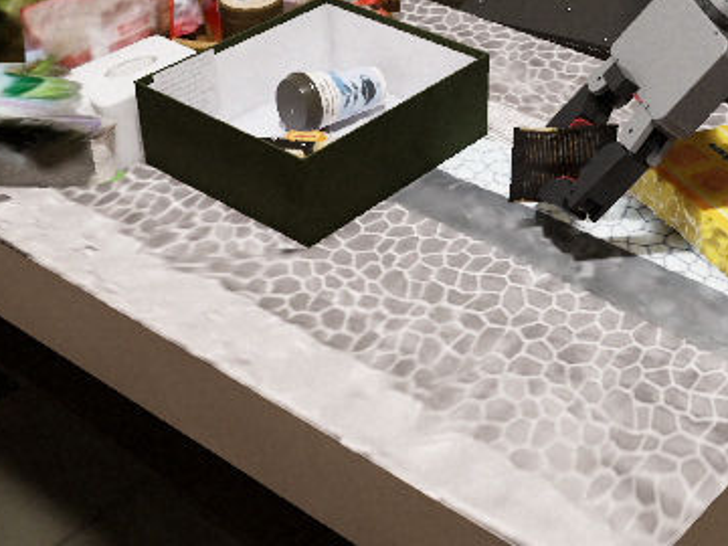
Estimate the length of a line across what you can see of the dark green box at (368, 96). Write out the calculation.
True size ≈ 40.7 cm
Endpoints: (181, 181), (477, 48)
Size in the image = √((477 − 181)² + (181 − 48)²) = 325 px
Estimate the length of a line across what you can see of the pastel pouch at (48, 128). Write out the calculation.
True size ≈ 15.2 cm
Endpoints: (48, 67), (48, 188)
Size in the image = 188 − 67 = 121 px
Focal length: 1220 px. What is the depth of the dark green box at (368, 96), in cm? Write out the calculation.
Distance from the camera = focal length × true size / size in the image = 1220 × 40.7 / 325 = 152.8 cm
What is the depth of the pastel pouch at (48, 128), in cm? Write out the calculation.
Distance from the camera = focal length × true size / size in the image = 1220 × 15.2 / 121 = 153.3 cm
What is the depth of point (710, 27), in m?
1.295
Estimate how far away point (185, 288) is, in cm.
132.7
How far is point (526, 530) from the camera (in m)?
1.049
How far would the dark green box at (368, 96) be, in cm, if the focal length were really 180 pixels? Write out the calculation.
Distance from the camera = focal length × true size / size in the image = 180 × 40.7 / 325 = 22.5 cm
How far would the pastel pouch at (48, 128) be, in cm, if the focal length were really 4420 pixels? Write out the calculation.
Distance from the camera = focal length × true size / size in the image = 4420 × 15.2 / 121 = 555.2 cm
